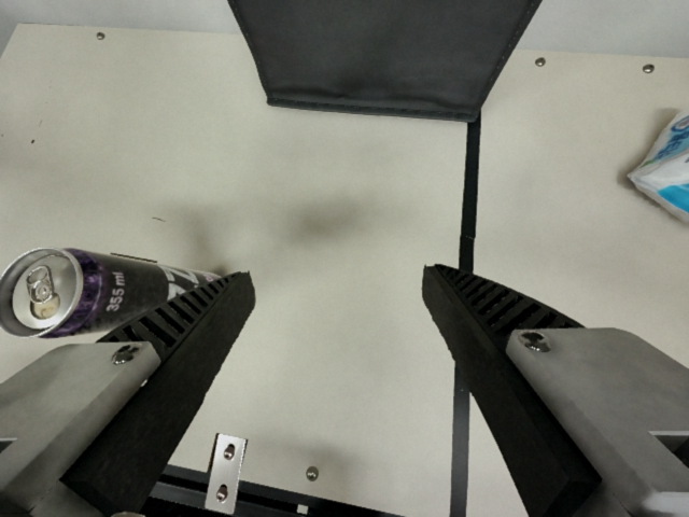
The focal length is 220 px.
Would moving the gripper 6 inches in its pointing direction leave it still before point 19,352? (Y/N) N
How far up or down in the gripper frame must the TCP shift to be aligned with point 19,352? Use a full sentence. The up/down offset of point 19,352 from the tool axis, in the end effector's frame, is 6.4 inches down.
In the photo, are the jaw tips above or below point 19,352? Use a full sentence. In the photo, the jaw tips are above point 19,352.
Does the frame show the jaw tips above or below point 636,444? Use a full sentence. The jaw tips appear above point 636,444 in the frame.
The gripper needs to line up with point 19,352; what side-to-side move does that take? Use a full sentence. The side offset from the fingertips to point 19,352 works out to 16.0 inches to the left.
